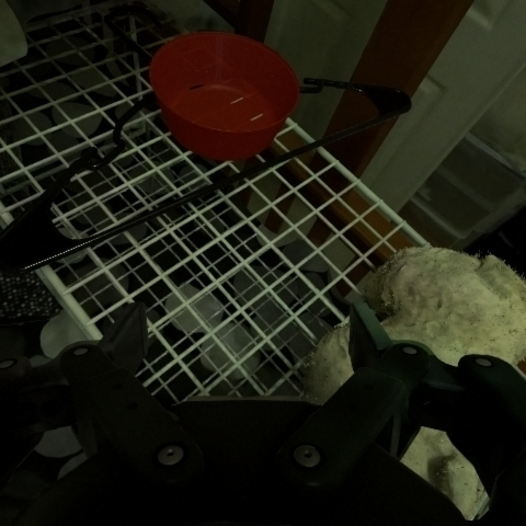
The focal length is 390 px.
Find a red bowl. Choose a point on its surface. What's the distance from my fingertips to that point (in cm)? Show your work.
Where the fingertips would meet: at (248, 312), depth ≈ 17.5 cm
Red bowl: at (208, 123), depth ≈ 34.9 cm
Ahead = object depth - fingertip depth = 34.9 - 17.5 = 17.4 cm
Right of the fingertips ≈ -3.8 cm
Down from the fingertips ≈ -14.6 cm
Distance = √(ahead² + right² + down²) = √(17.4² + (-3.8)² + (-14.6)²) = 23.0 cm
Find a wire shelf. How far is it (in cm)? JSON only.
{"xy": [362, 187], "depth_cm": 34.8}
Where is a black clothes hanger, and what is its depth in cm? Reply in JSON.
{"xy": [39, 238], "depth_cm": 26.9}
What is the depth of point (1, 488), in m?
0.10
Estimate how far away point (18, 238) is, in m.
0.27
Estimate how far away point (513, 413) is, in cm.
9.0
